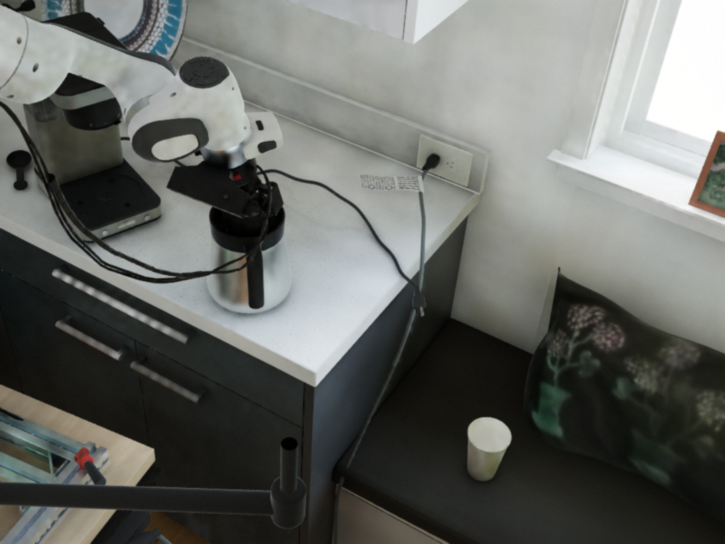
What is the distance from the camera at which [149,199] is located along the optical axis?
1.887 metres

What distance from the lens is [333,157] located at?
2.107 meters

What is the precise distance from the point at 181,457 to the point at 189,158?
66.5 cm

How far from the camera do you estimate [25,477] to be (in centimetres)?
151.5

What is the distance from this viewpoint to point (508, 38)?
181.4cm

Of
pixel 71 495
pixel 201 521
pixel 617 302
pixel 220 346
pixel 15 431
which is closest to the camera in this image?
pixel 71 495

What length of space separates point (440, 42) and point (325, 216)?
16.56 inches

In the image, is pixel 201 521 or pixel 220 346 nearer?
pixel 220 346

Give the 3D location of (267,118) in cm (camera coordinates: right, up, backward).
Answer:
(-15.1, 24.5, -150.7)

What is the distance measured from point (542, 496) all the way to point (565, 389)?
0.740ft

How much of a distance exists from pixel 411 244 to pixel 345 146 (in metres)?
0.364

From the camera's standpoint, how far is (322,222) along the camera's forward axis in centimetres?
193.3

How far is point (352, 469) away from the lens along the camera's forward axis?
1.956 meters

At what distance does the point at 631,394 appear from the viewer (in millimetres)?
1890

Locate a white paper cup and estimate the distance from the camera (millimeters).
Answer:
(489, 457), 1870 millimeters

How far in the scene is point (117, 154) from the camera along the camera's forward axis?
1.949 metres

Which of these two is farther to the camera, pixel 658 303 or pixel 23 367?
pixel 23 367

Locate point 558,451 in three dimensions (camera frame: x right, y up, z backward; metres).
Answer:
(0.419, -0.383, -2.010)

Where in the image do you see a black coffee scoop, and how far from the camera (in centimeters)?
[17,158], 202.0 centimeters
